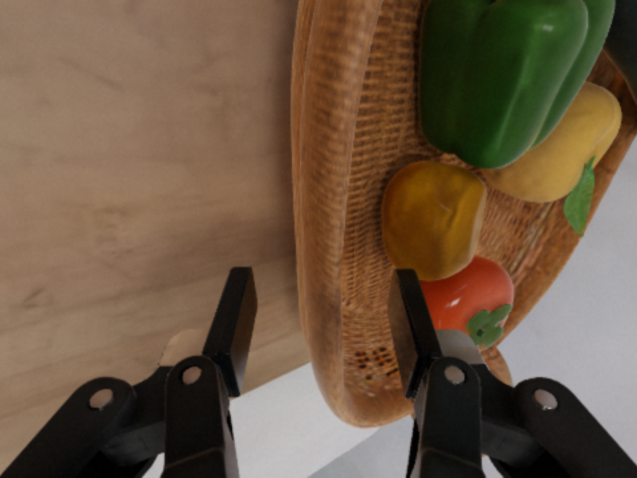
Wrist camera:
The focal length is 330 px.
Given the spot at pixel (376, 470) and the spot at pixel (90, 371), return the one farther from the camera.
The spot at pixel (376, 470)

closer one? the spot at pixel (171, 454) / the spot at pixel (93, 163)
The spot at pixel (171, 454)

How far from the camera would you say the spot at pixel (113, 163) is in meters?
Approximately 0.128 m

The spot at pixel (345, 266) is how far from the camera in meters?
Approximately 0.228 m

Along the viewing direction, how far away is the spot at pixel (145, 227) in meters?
Approximately 0.147 m

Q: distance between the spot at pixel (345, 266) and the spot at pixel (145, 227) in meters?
Approximately 0.127 m

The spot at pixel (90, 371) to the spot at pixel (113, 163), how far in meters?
Approximately 0.108 m

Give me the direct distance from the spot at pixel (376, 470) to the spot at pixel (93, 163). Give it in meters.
Approximately 0.927 m

